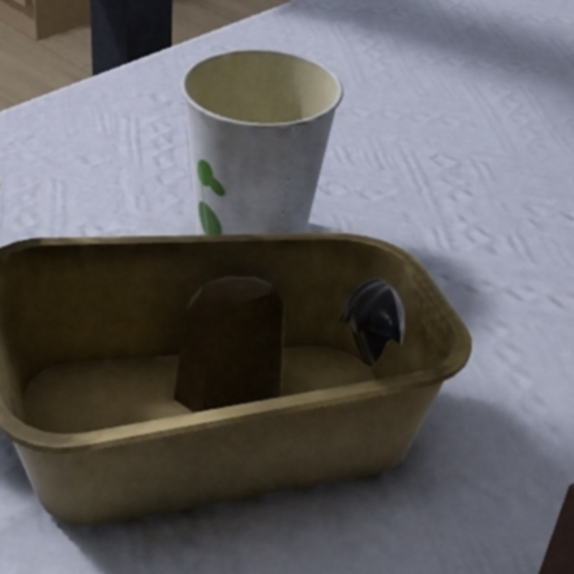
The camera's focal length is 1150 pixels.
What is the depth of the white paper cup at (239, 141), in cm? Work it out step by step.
Physical size: about 6.0 cm
Edge pixels: (189, 141), (326, 141)
Size in pixels = 326 - 189 = 137 px
Distance = focal length * physical size / size in pixels = 1150 * 6.0 / 137 = 50.4 cm
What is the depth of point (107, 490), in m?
0.402
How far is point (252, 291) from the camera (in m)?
0.431
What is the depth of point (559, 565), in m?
0.146
